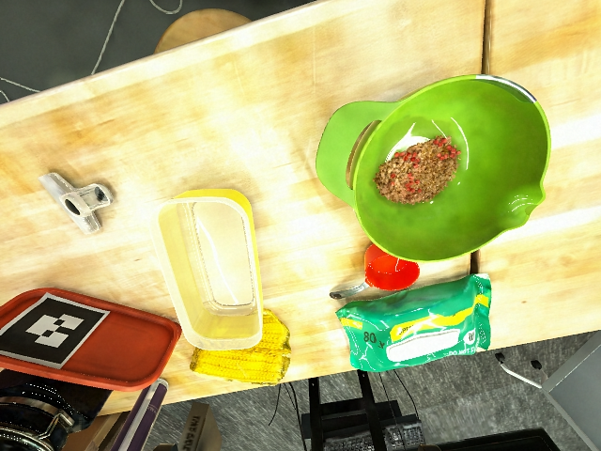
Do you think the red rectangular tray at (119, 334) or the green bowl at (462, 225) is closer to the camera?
The green bowl, I think.
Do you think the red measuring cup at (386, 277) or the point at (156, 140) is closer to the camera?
The point at (156, 140), I think.
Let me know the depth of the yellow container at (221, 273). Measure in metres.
The depth is 0.388 metres.
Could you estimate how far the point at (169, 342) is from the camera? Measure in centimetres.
Approximately 40.3 centimetres.
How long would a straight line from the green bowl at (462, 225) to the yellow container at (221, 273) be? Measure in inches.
Just about 13.7 inches.
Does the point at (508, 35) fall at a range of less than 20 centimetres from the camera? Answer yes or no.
no
